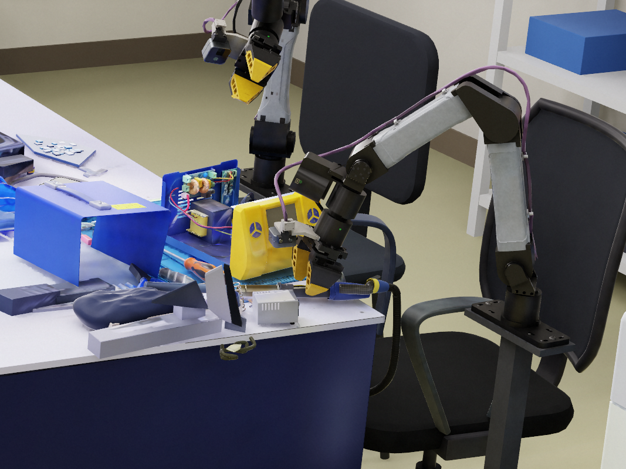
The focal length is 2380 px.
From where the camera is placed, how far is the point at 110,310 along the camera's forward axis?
3932 mm

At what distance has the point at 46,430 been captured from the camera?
3860 millimetres

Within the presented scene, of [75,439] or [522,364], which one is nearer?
[75,439]

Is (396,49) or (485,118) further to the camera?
(396,49)

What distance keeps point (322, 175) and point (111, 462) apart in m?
0.617

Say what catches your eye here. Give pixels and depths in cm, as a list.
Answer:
- blue metal cover [58, 254]: 411.9 cm
- light grey metal box [277, 300]: 404.6 cm

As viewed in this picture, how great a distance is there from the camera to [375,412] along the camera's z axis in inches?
175.40

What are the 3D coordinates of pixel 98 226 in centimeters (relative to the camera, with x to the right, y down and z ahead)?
(-38.9, -1.4, 432.7)

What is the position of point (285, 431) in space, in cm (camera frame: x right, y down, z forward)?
(-4.8, 34.3, 413.7)

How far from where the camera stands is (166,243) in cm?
439.5

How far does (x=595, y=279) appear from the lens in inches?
179.71

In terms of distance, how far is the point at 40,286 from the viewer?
13.255 feet

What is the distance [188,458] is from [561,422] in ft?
2.838

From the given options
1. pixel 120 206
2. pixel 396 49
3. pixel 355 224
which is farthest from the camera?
pixel 396 49

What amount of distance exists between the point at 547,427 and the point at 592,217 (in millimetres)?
417

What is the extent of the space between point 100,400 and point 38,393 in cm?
11.8

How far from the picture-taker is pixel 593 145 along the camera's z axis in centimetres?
465.3

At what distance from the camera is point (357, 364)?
4.177 metres
